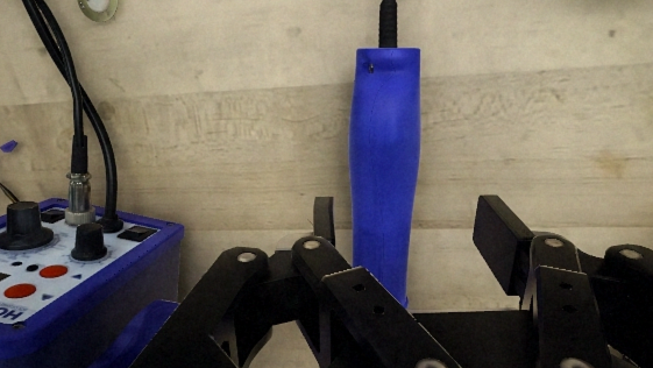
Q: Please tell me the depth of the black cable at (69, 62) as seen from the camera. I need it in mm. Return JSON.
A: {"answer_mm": 255}
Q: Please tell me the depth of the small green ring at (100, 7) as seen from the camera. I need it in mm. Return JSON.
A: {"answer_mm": 263}
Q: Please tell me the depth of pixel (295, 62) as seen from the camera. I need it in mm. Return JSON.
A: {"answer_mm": 255}
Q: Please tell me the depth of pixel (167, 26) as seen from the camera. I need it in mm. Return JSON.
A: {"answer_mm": 262}
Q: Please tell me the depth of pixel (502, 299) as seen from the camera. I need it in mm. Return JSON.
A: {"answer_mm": 271}
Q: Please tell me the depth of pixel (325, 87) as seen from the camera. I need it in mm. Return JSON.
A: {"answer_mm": 256}
